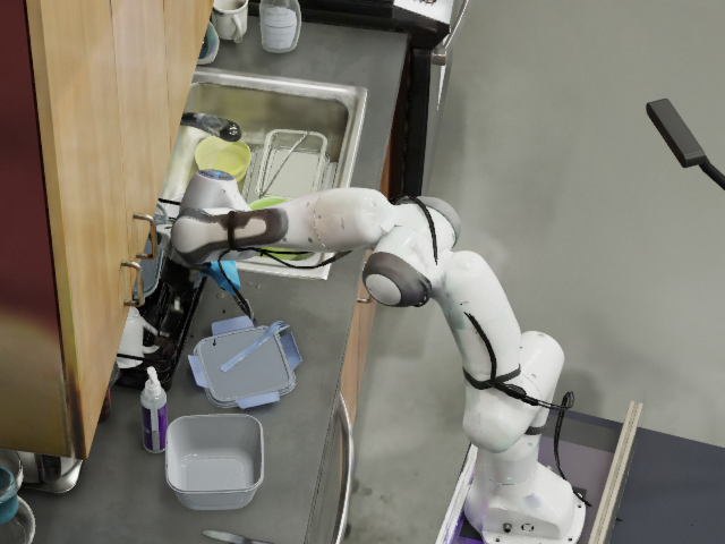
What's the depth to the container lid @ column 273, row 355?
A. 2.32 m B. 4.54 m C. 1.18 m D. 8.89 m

B.

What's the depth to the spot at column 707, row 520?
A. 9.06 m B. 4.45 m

B.

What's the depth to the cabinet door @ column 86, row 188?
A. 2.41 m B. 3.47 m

B.

